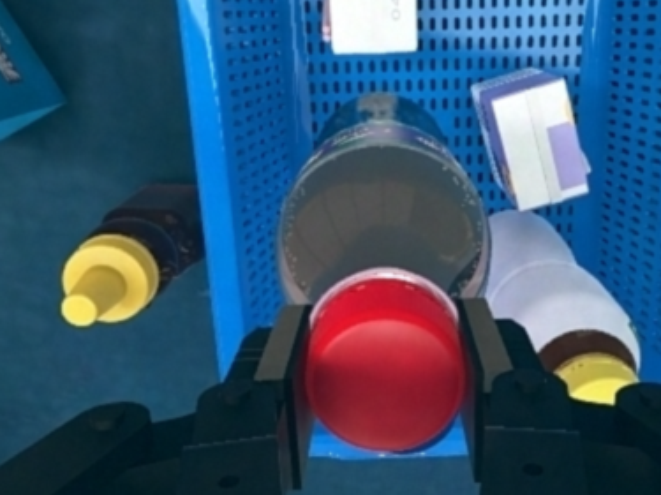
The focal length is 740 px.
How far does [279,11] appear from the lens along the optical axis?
0.441 metres

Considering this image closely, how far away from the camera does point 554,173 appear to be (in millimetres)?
380

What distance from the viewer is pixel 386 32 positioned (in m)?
0.348

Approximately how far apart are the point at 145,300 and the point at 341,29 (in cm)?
16.0

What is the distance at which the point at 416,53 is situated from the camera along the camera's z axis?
17.80 inches

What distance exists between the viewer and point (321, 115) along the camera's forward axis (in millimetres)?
467

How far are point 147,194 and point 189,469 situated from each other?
1.235ft

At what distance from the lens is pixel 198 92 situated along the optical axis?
1.197ft

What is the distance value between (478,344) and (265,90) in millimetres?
316

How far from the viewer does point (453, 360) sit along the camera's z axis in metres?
0.133

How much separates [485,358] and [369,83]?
13.94 inches

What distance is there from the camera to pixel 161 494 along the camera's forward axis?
11.3cm

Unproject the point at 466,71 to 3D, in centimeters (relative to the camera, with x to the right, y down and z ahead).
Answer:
(8.5, -10.9, 45.3)

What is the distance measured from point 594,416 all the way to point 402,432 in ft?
0.124

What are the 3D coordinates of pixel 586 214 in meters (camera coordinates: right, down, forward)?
(0.169, -0.022, 0.473)

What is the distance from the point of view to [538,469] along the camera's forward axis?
86 millimetres

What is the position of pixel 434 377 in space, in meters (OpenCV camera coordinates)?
(0.019, 0.024, 0.133)
